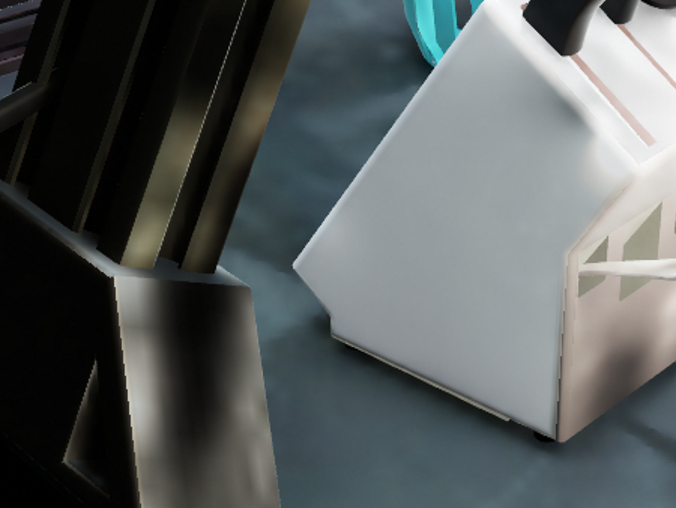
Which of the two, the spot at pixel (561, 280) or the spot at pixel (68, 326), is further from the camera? the spot at pixel (561, 280)
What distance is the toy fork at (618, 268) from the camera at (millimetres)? 586 mm
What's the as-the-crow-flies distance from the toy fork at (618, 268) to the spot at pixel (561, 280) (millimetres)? 16 mm
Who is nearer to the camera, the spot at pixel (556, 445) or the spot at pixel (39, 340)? the spot at pixel (39, 340)
